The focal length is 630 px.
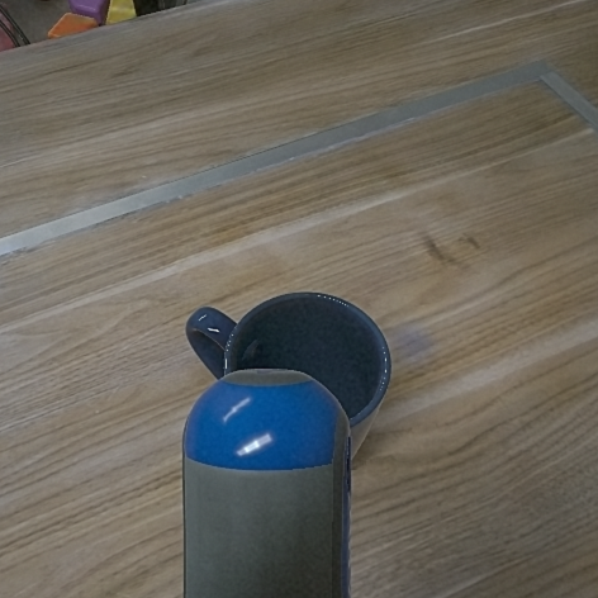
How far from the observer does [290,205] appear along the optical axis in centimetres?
52.6

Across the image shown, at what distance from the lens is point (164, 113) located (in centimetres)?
59.2

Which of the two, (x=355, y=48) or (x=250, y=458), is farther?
(x=355, y=48)

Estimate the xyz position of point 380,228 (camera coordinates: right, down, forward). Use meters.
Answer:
(0.065, -0.056, 0.513)

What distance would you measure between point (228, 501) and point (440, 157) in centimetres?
49.7

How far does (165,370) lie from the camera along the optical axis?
43.4 cm

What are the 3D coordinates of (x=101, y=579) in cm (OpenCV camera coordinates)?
(-11.4, 16.2, 35.3)

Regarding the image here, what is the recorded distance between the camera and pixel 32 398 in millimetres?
419

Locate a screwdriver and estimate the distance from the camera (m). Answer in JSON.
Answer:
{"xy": [260, 569], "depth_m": 0.109}

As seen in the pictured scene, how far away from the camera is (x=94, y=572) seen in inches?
13.98

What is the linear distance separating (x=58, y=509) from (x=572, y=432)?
1.075ft

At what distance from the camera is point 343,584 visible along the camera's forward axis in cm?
11.8

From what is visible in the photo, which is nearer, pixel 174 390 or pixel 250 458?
pixel 250 458

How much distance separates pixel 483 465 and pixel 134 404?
9.02 inches

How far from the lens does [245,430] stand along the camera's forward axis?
110 millimetres

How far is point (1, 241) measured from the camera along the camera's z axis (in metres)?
0.499

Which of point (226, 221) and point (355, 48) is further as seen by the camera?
point (355, 48)

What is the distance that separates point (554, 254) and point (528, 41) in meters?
0.278
